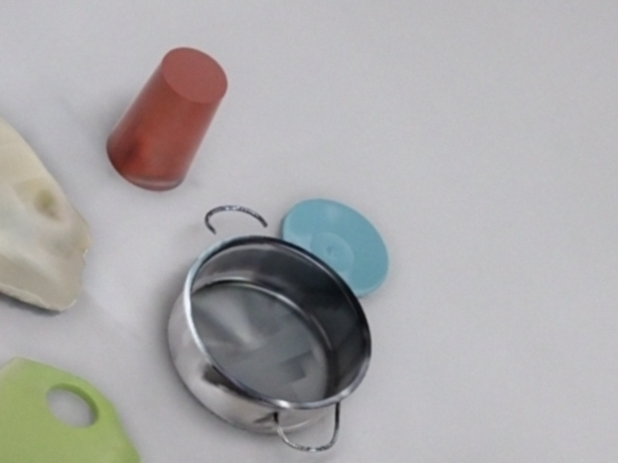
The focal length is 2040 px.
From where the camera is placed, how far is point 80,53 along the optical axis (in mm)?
1048

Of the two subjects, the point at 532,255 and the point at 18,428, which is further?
the point at 532,255

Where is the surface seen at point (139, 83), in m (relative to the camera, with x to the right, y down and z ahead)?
(-0.087, -0.076, 1.054)

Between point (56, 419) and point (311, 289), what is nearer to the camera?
point (56, 419)

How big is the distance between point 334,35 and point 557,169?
14.6 cm

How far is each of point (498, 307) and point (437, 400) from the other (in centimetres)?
8.0

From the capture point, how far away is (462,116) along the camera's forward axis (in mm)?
1146

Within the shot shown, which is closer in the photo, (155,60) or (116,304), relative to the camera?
(116,304)

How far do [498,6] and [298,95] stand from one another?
0.177 m

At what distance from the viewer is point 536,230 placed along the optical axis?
1.117m

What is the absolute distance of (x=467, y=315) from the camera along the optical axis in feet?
3.467

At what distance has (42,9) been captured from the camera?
3.462 feet

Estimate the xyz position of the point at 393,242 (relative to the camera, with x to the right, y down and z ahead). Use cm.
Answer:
(4.4, 0.6, 106.5)

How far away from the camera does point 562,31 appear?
122.8cm

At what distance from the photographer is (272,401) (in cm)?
92.6

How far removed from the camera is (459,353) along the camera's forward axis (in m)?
1.038

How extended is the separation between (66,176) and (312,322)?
14.0 cm
